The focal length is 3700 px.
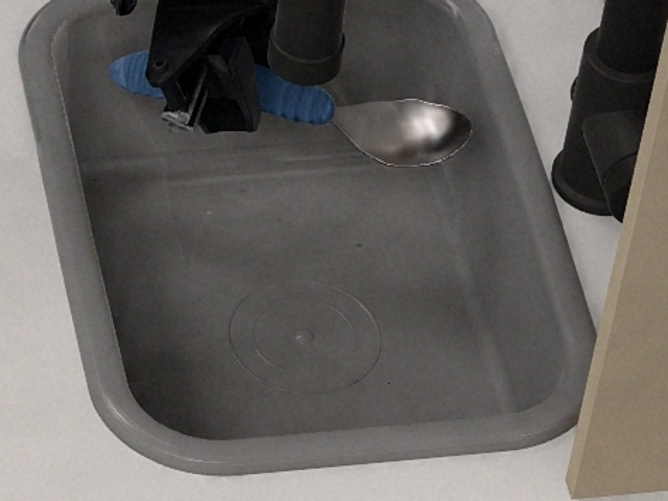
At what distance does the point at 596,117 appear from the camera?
1325 millimetres

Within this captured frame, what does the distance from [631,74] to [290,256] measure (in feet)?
0.56

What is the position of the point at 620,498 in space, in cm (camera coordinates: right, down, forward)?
(9.8, 8.5, 126.2)

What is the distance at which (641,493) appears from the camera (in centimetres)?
126.5

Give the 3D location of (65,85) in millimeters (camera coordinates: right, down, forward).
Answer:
(-102, -63, 1408)

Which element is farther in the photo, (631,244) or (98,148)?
(98,148)

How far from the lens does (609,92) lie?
131.6 centimetres

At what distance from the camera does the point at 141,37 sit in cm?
141.4

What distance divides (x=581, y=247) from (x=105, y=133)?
20.3 cm

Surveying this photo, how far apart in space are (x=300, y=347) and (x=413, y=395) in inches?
1.84

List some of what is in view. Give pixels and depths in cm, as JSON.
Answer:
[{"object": "blue handled metal spoon", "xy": [384, 141], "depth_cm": 137.7}]

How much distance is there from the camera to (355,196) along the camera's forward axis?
4.728ft

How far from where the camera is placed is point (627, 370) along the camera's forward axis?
47.85 inches

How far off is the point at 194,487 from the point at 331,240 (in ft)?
0.66

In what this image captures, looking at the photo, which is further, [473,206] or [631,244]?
[473,206]

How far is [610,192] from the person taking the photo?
130.7 centimetres

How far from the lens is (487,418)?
4.182 ft

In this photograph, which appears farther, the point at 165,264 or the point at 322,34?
the point at 165,264
